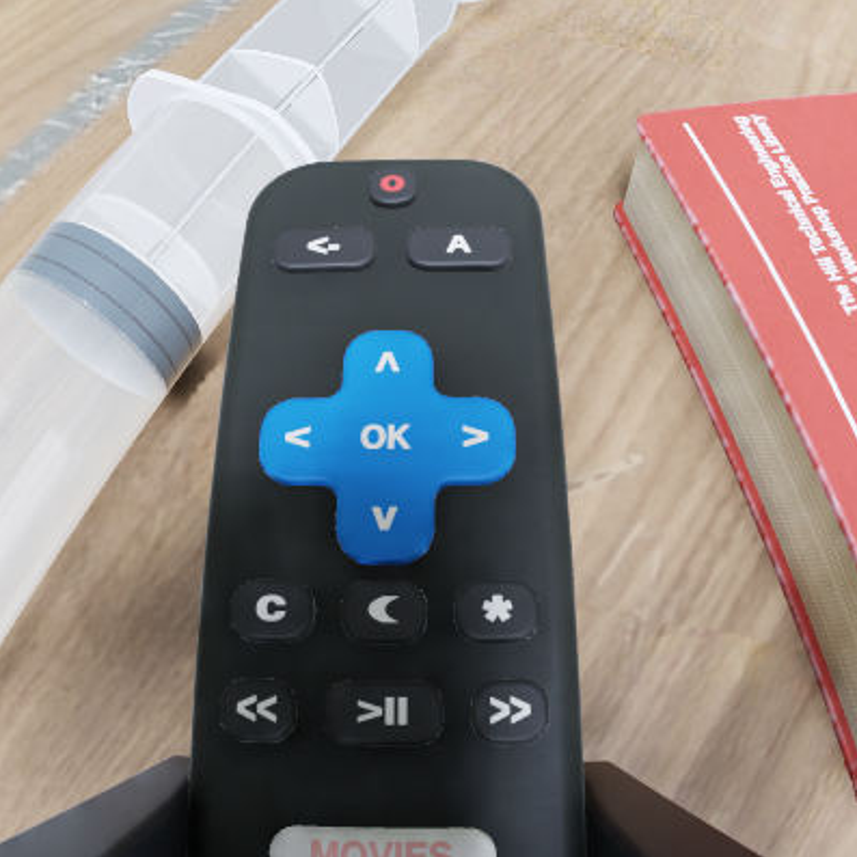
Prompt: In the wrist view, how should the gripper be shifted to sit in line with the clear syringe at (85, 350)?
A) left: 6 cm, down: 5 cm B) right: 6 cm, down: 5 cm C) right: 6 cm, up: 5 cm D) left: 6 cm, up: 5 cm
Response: D) left: 6 cm, up: 5 cm

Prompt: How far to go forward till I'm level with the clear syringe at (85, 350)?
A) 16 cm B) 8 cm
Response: B) 8 cm

